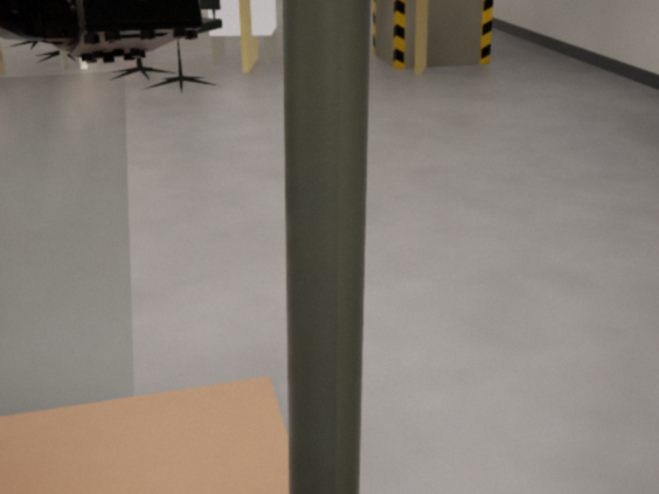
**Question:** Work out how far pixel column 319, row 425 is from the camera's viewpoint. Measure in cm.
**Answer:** 20.2

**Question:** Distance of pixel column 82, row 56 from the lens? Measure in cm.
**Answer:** 36.6

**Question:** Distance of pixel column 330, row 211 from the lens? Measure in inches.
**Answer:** 7.2

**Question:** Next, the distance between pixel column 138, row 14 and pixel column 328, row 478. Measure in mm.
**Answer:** 182

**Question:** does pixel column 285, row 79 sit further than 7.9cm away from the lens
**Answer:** Yes

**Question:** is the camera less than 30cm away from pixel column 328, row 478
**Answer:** Yes

